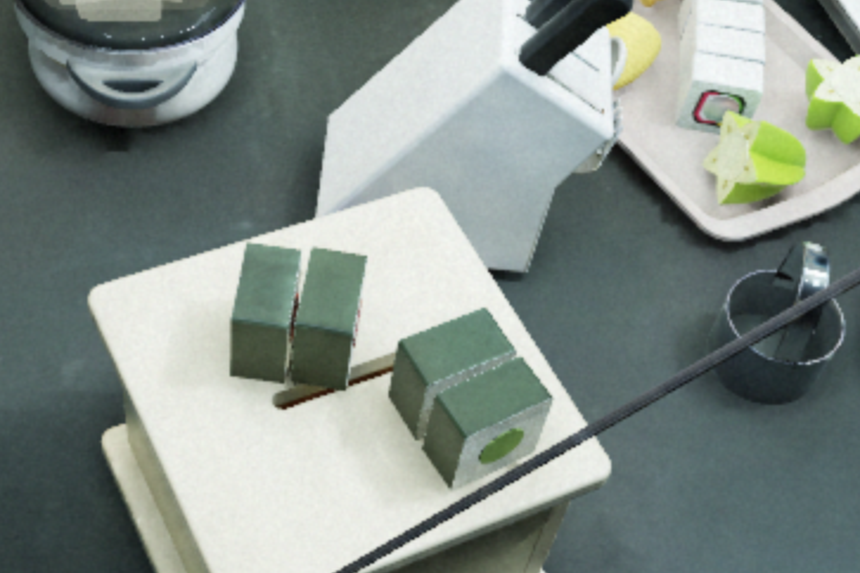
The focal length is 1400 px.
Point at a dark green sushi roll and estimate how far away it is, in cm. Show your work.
Pixel: (268, 266)
Edges: (253, 378), (275, 246)
Size in pixels = sqrt((275 - 253)^2 + (378 - 246)^2) = 134 px
True size: about 4.9 cm
Distance = focal length * true size / size in pixels = 1400 * 4.9 / 134 = 51.2 cm
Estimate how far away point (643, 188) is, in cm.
73.7
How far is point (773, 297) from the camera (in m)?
0.68
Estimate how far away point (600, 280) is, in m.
0.70
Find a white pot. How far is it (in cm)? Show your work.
Pixel: (126, 95)
Edges: (33, 66), (233, 66)
Size in pixels = 233 - 33 = 200 px
True size: about 10.3 cm
Distance = focal length * true size / size in pixels = 1400 * 10.3 / 200 = 72.1 cm
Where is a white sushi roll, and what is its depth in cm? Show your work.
Pixel: (707, 91)
Edges: (680, 89), (760, 102)
Size in pixels = sqrt((760 - 680)^2 + (102 - 89)^2) = 81 px
True size: about 4.2 cm
Distance = focal length * true size / size in pixels = 1400 * 4.2 / 81 = 72.6 cm
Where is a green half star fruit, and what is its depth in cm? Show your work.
Pixel: (780, 157)
Edges: (738, 203), (773, 125)
Size in pixels = sqrt((773 - 738)^2 + (203 - 125)^2) = 85 px
True size: about 4.5 cm
Distance = focal length * true size / size in pixels = 1400 * 4.5 / 85 = 74.1 cm
